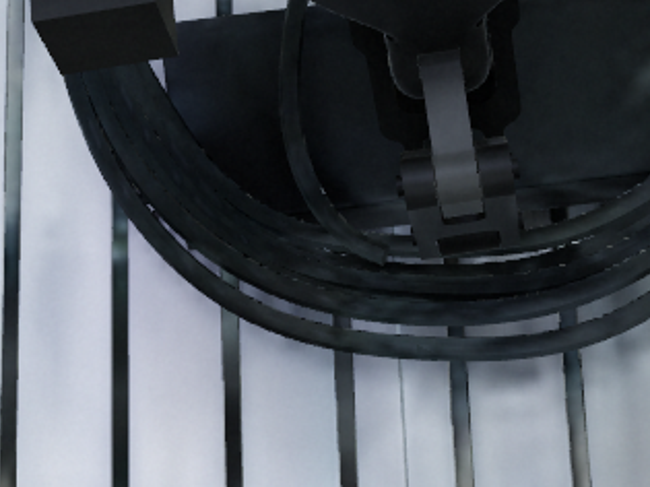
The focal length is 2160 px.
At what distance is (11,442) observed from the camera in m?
0.573

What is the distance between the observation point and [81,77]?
1.917 feet

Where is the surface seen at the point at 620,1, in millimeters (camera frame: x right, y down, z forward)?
(80, -66, 590)

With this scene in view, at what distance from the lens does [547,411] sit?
0.569 metres

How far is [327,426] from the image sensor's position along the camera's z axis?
0.570 meters

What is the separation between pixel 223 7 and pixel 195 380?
0.370 feet

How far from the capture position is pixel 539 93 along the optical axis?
0.581 m

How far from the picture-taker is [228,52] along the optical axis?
0.589 meters

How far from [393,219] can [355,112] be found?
31 millimetres

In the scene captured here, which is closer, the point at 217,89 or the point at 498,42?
the point at 498,42

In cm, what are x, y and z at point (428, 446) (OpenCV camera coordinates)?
(2.7, 5.3, 56.7)

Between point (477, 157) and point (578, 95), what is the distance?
0.114 meters

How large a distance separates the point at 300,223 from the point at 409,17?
0.116 m

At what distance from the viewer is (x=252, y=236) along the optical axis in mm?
566

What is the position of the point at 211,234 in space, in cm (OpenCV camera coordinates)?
(-3.0, -0.2, 56.5)

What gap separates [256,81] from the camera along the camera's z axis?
1.920 feet

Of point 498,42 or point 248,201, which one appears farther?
point 248,201

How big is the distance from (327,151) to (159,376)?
7.5cm

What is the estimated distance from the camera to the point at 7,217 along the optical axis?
597 mm

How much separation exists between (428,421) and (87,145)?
0.385 feet
